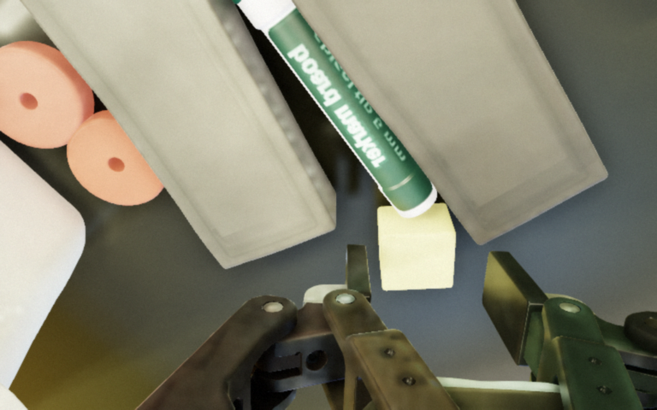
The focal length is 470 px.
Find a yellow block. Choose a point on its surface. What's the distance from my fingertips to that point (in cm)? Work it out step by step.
Where the fingertips would meet: at (423, 271), depth ≈ 17.2 cm
Yellow block: at (423, 248), depth ≈ 17.7 cm
Forward = object depth - fingertip depth = 17.7 - 17.2 = 0.5 cm
Right of the fingertips ≈ 0.1 cm
Down from the fingertips ≈ -0.8 cm
Straight-line distance = √(forward² + right² + down²) = √(0.5² + 0.1² + (-0.8)²) = 0.9 cm
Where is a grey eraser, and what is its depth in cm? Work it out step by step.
Location: (200, 115)
Edge pixels: (135, 146), (260, 52)
Size in the image = √((260 - 135)² + (146 - 52)²) = 156 px
True size ≈ 5.1 cm
Depth = focal length · true size / size in the image = 470 · 5.1 / 156 = 15.4 cm
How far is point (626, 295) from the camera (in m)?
0.215
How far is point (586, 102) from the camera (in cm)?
16.9
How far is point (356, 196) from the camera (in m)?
0.192
